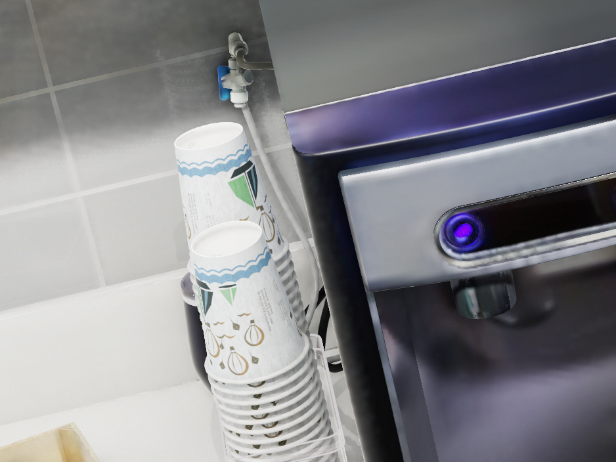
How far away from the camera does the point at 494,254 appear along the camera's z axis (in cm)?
251.4

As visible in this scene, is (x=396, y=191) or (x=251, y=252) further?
(x=251, y=252)

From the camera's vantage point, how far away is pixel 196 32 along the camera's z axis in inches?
121.48

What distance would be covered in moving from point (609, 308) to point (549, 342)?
5.4cm

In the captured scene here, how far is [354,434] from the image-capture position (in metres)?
3.035

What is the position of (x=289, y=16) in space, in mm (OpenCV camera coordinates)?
(-15, -175, 2753)

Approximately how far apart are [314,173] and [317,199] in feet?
0.072

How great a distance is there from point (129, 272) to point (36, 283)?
0.287ft

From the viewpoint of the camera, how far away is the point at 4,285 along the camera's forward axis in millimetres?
3166

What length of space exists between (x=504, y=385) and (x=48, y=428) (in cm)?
66.0

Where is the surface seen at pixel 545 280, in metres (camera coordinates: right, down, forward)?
(0.184, 0.039, 2.623)

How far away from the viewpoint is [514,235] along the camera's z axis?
250.8 cm

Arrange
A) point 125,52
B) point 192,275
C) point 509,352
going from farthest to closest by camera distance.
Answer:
point 125,52 → point 192,275 → point 509,352

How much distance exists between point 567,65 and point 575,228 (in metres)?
0.126

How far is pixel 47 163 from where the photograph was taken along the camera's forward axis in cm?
312.2

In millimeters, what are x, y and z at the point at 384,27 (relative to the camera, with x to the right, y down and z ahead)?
(61, -162, 2687)

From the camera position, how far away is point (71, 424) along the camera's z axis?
3.028 meters

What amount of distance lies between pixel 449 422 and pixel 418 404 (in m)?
0.043

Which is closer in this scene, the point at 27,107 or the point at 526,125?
the point at 526,125

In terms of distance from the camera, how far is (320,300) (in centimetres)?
315.2

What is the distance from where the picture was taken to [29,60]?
10.110ft

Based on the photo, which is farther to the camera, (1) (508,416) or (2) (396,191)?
(1) (508,416)

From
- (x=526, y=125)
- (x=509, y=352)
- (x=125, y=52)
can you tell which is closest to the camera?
(x=526, y=125)
